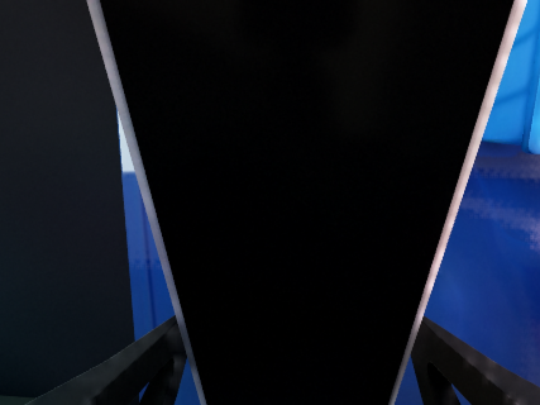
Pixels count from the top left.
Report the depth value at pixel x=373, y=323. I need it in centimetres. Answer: 9.0
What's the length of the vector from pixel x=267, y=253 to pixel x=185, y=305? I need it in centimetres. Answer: 3.3
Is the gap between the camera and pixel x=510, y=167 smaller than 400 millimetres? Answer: Yes.
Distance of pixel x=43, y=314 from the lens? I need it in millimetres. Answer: 1112
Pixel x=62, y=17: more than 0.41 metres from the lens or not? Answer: Yes.
